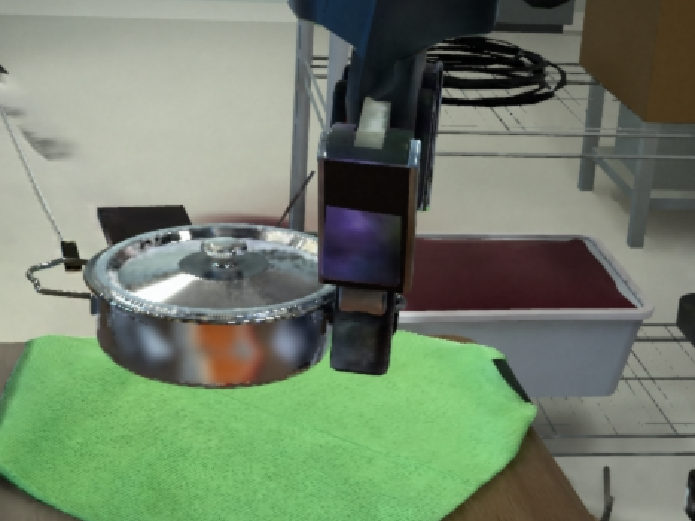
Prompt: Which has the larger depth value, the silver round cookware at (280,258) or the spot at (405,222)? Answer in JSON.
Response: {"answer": "silver round cookware at (280,258)"}

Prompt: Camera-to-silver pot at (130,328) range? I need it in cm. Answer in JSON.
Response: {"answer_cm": 53}

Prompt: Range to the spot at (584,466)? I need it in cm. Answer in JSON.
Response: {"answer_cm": 227}

